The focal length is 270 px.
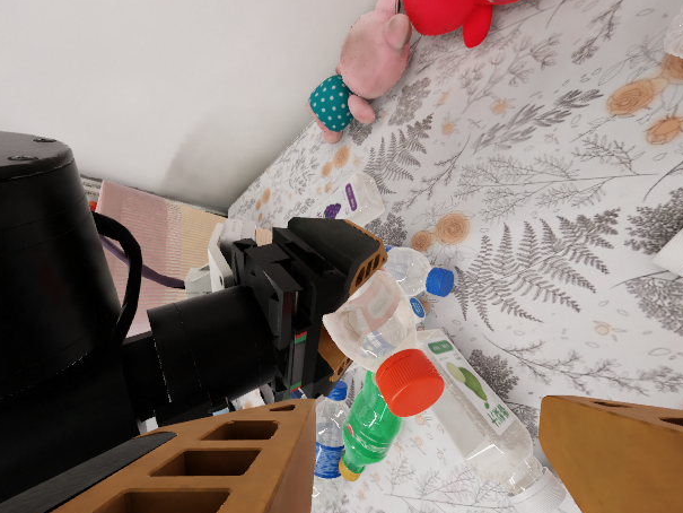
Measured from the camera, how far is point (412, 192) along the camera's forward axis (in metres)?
0.374

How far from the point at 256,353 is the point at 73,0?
0.545 m

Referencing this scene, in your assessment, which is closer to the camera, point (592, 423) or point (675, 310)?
point (592, 423)

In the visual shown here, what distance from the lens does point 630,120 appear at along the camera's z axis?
0.765 feet

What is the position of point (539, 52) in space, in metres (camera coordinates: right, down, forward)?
(0.203, -0.210, 0.288)

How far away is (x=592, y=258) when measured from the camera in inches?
9.38

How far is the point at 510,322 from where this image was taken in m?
0.274

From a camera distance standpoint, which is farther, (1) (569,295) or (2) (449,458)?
(2) (449,458)

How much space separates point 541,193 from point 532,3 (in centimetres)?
21.1

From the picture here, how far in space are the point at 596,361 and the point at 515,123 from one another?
237 mm

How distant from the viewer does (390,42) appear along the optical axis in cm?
35.2

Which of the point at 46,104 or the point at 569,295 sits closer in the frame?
the point at 569,295

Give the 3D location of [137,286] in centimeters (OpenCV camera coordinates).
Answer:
(-9.3, 1.4, 12.3)

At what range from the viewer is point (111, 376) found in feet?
0.318

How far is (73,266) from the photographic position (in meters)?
0.075

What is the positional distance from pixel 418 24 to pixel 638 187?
306 mm

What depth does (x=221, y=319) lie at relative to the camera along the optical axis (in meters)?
0.125
